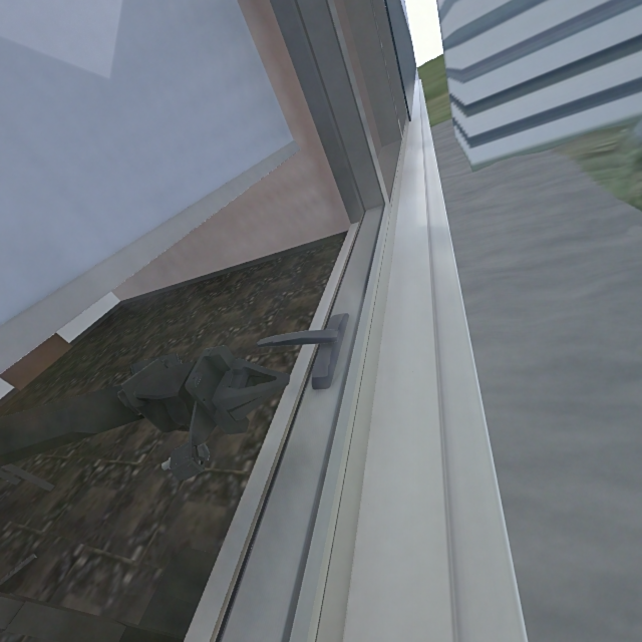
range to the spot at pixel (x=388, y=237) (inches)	37.5
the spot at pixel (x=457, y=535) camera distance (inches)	14.4
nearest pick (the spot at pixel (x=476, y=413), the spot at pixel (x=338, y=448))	spot at pixel (x=338, y=448)
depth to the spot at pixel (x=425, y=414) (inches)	19.6
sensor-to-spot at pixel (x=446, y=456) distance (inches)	17.3
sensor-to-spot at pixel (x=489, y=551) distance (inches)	13.7
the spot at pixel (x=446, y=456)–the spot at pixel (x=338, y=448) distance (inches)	7.1
